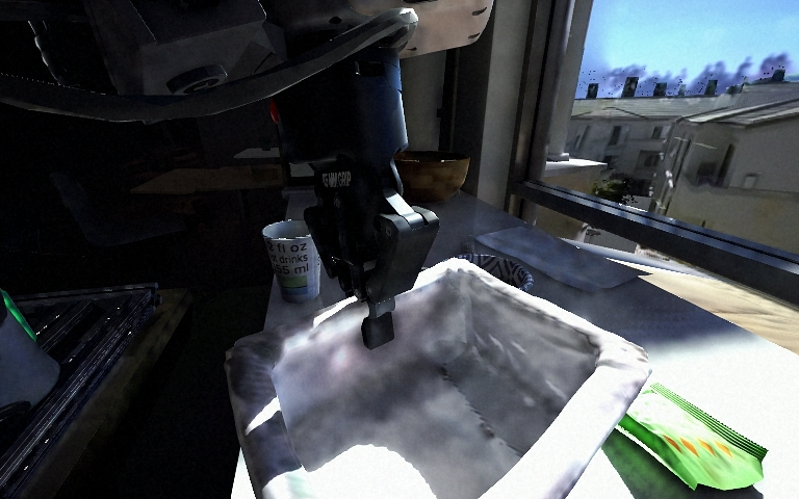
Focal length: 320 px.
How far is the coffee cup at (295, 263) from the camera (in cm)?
51.7
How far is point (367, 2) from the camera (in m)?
0.14
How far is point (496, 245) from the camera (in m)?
0.71
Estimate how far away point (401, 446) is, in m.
0.19
